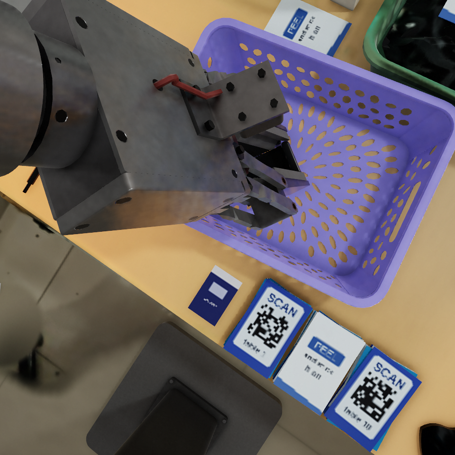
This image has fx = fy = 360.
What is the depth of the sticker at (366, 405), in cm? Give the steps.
Physical size ≈ 7.8 cm
Opposite edges: (346, 433), (398, 364)
Size in pixels = √((398 − 346)² + (433 − 364)²) = 86 px
Distance = focal length × physical size / size in pixels = 360 × 7.8 / 86 = 32.7 cm
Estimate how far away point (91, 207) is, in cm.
12.1
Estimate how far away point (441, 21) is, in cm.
30.0
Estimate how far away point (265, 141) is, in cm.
29.6
